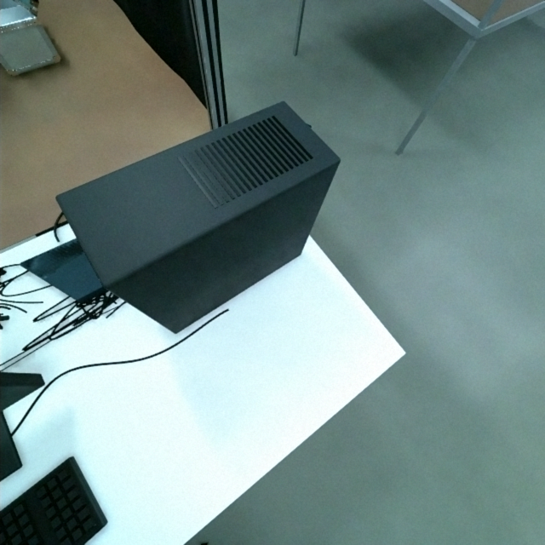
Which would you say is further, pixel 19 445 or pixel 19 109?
pixel 19 109

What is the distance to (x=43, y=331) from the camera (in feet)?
1.976

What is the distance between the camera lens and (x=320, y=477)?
3.779 ft

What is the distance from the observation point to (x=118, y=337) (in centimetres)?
61.1

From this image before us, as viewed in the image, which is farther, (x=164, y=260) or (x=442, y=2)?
(x=442, y=2)

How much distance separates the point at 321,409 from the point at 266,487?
2.617 feet

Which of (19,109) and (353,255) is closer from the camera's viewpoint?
(19,109)

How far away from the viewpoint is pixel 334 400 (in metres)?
0.601

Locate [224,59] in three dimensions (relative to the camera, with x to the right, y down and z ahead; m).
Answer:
(-0.360, -1.596, 2.066)

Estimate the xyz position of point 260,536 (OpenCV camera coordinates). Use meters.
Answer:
(-0.048, 1.017, 1.065)

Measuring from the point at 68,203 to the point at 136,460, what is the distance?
0.486 m

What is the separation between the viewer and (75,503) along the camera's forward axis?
0.485m

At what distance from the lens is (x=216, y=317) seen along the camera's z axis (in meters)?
0.641

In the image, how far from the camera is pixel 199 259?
394mm

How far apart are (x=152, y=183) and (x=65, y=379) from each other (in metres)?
0.481

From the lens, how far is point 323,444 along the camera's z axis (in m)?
1.197

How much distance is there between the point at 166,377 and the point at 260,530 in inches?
36.63
